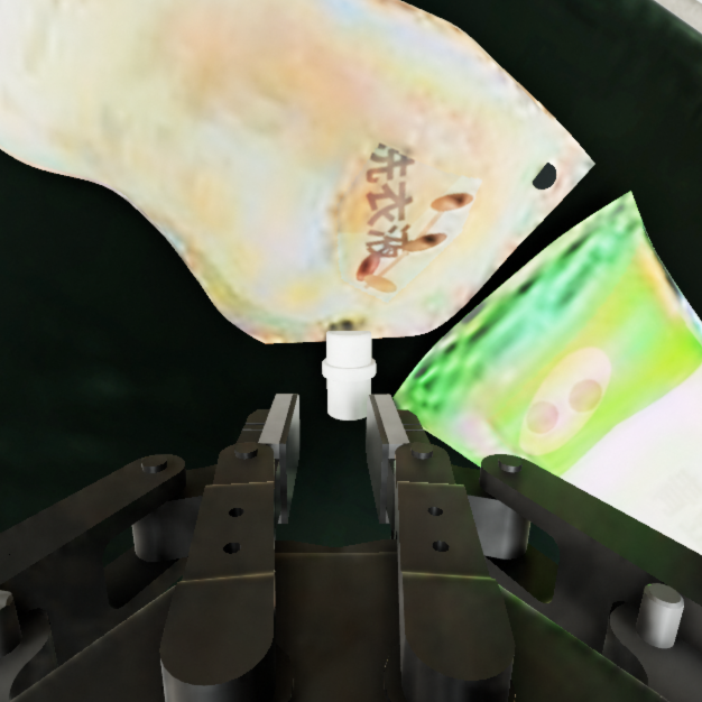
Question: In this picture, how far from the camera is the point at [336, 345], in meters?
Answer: About 0.162 m.

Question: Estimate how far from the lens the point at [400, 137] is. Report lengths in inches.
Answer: Estimated at 5.4 in.

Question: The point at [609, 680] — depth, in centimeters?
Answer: Roughly 5.8 cm from the viewpoint.

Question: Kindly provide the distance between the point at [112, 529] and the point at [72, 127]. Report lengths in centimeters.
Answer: ~11.4 cm

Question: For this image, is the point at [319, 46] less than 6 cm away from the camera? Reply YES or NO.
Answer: NO

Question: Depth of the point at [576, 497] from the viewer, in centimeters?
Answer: Close to 9.5 cm.

